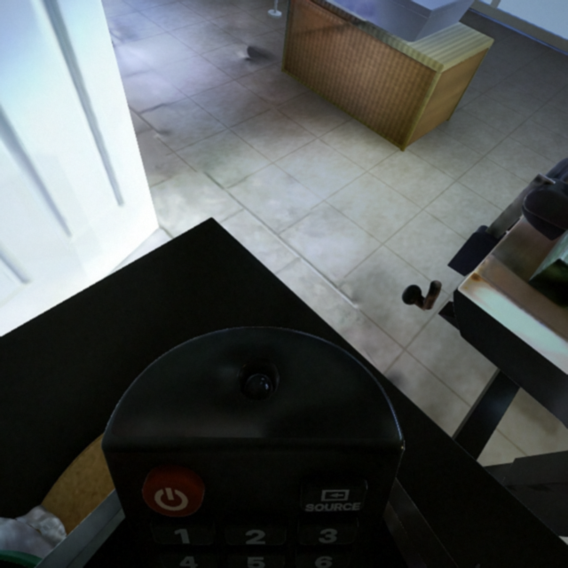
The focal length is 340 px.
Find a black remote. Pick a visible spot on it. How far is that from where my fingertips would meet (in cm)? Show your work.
Where the fingertips would meet: pixel (260, 515), depth ≈ 7.7 cm
Black remote: pixel (231, 422), depth ≈ 5.0 cm
Ahead = object depth - fingertip depth = 5.0 - 7.7 = -2.7 cm
Right of the fingertips ≈ -0.2 cm
Down from the fingertips ≈ -3.2 cm
Straight-line distance = √(ahead² + right² + down²) = √((-2.7)² + (-0.2)² + (-3.2)²) = 4.2 cm
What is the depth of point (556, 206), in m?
0.337
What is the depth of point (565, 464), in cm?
45.3
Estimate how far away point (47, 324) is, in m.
0.246
